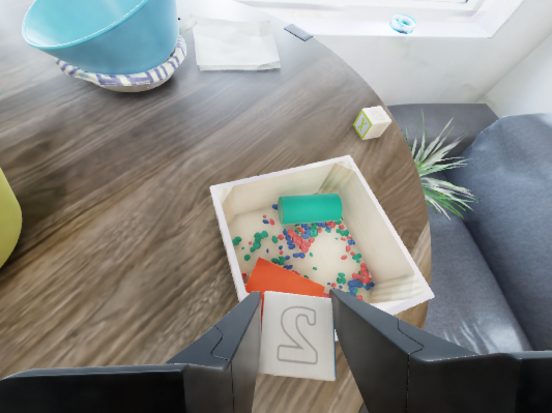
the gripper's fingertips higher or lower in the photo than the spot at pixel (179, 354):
higher
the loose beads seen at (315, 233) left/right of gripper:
right
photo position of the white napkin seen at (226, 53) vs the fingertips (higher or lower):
higher
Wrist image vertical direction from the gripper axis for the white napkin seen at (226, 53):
up
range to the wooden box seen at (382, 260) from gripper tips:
13 centimeters
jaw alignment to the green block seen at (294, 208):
right by 1 centimeter; up by 3 centimeters
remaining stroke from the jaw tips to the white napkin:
28 centimeters
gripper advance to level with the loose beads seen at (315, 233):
13 centimeters
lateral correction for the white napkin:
left
